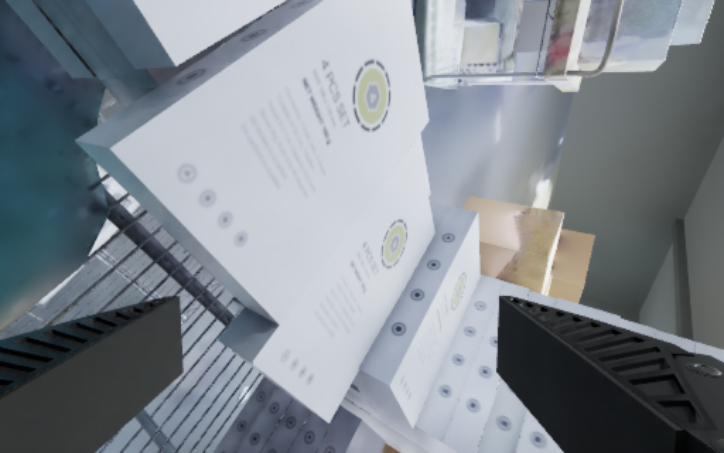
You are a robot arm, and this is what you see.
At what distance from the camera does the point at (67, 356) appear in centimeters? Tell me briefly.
Maybe 7.2 cm.
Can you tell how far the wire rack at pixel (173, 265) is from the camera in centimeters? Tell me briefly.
30.5 cm or so.
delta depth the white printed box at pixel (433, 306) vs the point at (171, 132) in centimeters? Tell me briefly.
By about 17.9 cm.
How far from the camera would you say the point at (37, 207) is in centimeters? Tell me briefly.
21.8 cm.
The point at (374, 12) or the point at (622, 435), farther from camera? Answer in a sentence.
It would be the point at (374, 12).
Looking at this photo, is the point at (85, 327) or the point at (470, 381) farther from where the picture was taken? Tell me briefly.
the point at (470, 381)
